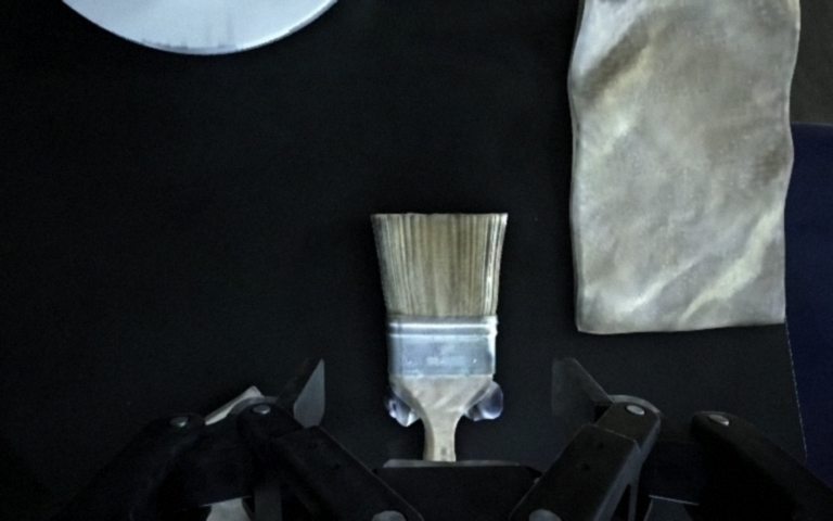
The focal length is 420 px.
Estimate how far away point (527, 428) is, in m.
0.24
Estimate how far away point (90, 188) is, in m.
0.22
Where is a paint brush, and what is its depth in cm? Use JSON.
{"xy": [459, 261], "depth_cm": 20.7}
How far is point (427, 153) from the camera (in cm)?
21.4
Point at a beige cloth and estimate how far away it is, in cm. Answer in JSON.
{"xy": [694, 236], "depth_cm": 21.4}
